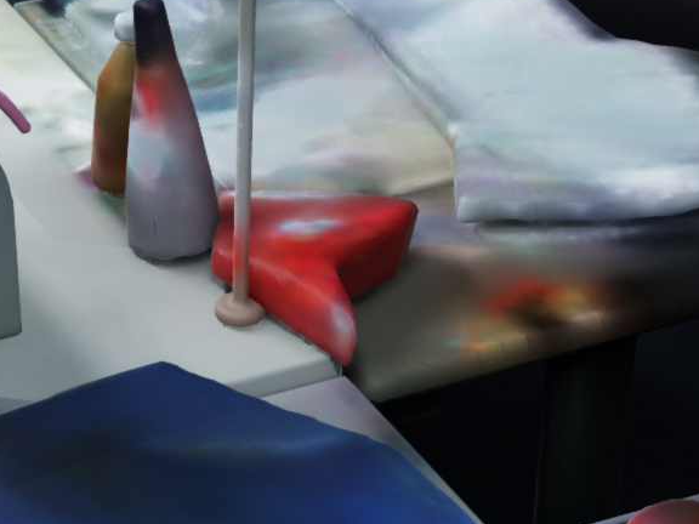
**Could you check which is nearer to the camera, pixel 45,406 or pixel 350,58?**
pixel 45,406

**In this photo, does the red bag located at 311,289 lie less than 2 metres from the point the shot was taken from?**
No

**how far away is pixel 66,428 from the camera in this shot
Use m. Leave out the unit.**
3.00

**What's the camera depth reading for the thread cone located at 168,218? Use m. Leave out the unit.**
3.26

**What's the depth of pixel 294,205 in this frame? Use m. Leave out the unit.**
3.31

**Compared with pixel 203,443, is pixel 395,161 farther from the camera?**
Yes

